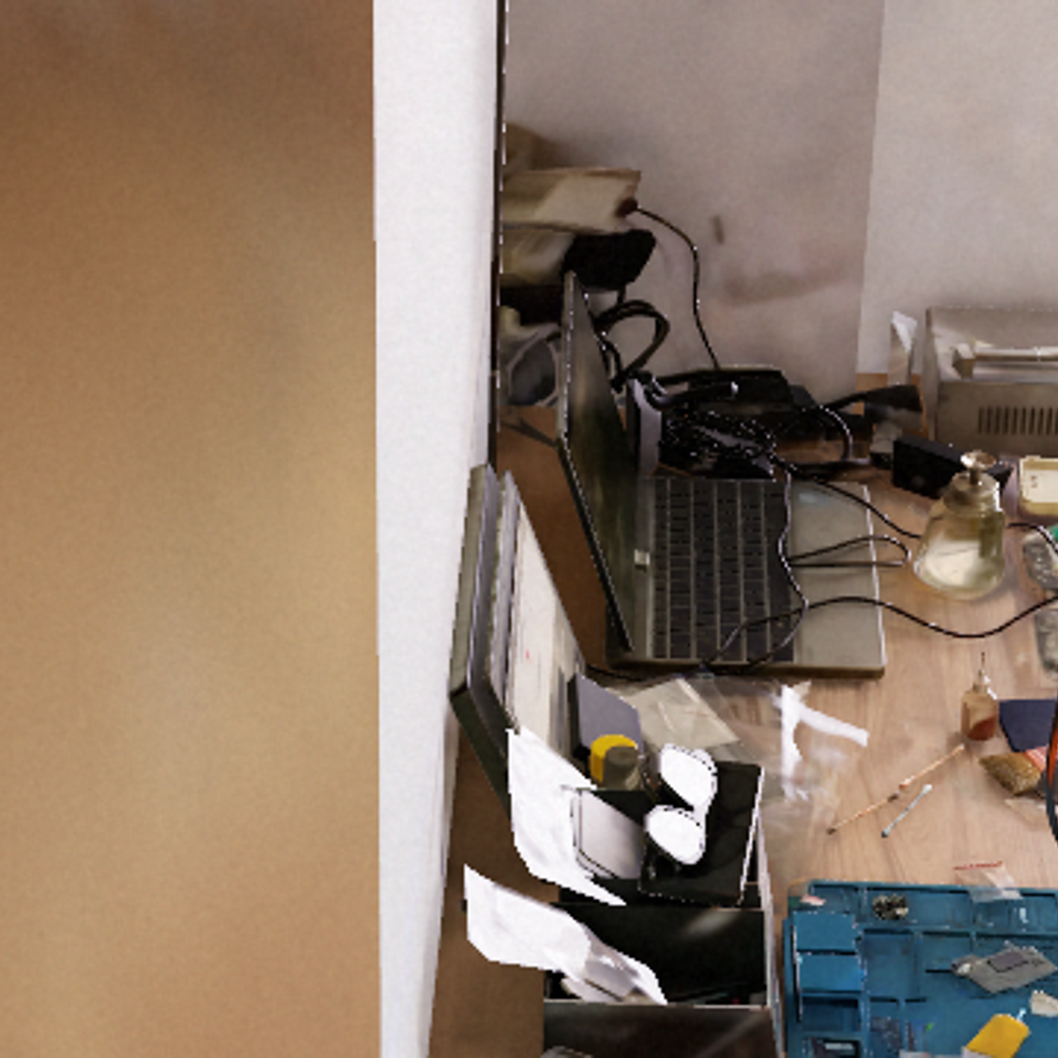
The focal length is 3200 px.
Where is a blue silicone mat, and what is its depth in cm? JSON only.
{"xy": [847, 980], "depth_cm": 203.1}
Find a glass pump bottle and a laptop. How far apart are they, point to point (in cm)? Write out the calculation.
Glass pump bottle: at (980, 548), depth ≈ 245.6 cm
Laptop: at (683, 539), depth ≈ 250.3 cm
Difference in the image plane ≈ 22.8 cm
Depth difference = 250.3 - 245.6 = 4.7 cm
Distance = √(difference in the image plane² + depth difference²) = √(22.8² + 4.7²) = 23.3 cm
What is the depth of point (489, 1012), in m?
2.007
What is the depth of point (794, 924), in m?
2.077
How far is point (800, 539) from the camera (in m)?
2.514
